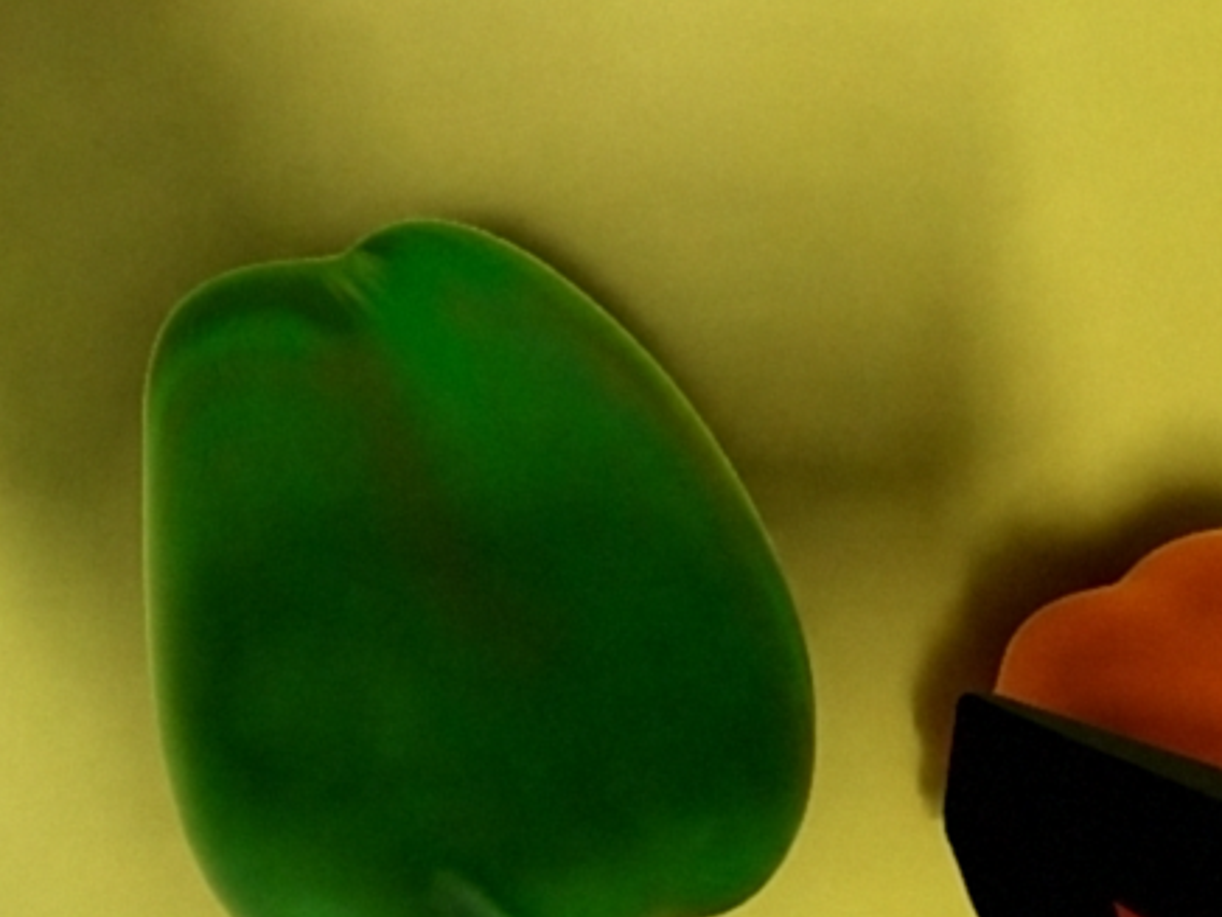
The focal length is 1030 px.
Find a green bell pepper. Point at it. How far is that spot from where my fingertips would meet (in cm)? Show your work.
Where the fingertips would meet: at (453, 758), depth ≈ 9.3 cm
Green bell pepper: at (592, 752), depth ≈ 9.8 cm
Ahead = object depth − fingertip depth = 9.8 − 9.3 = 0.5 cm
Right of the fingertips ≈ 1.3 cm
Down from the fingertips ≈ 0.2 cm
Straight-line distance = √(ahead² + right² + down²) = √(0.5² + 1.3² + 0.2²) = 1.4 cm
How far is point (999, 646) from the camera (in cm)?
15.5
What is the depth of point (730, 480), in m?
0.108
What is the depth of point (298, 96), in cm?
13.5
